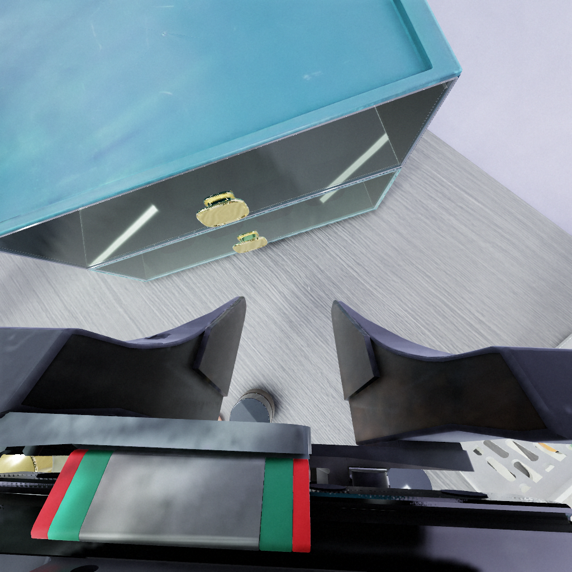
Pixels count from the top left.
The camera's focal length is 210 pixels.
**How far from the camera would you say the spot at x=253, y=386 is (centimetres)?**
26.8 centimetres

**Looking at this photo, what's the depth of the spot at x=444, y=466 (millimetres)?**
63 millimetres

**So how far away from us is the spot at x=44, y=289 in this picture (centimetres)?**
32.1 centimetres

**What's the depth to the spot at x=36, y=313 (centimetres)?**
31.7 centimetres

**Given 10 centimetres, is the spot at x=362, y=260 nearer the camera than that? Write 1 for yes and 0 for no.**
0

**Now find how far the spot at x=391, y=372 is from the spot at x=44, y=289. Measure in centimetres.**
47.1 centimetres

